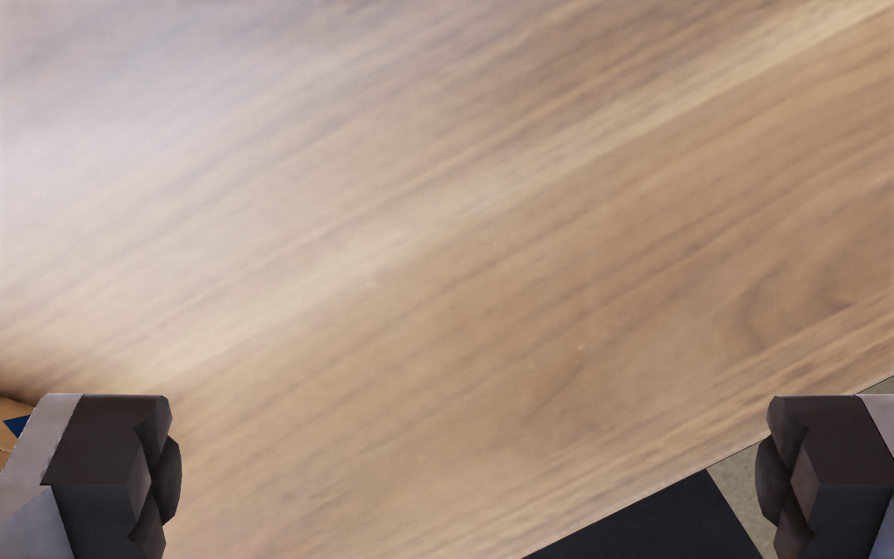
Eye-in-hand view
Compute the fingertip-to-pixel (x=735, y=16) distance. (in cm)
About 13.6 cm from pixel (x=735, y=16).
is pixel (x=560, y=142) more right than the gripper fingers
Yes
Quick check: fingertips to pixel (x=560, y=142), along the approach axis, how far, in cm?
About 11.0 cm, forward only.
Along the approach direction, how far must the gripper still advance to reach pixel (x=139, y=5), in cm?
About 9.7 cm, forward only.
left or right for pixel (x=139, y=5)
Pretty sure it's left.
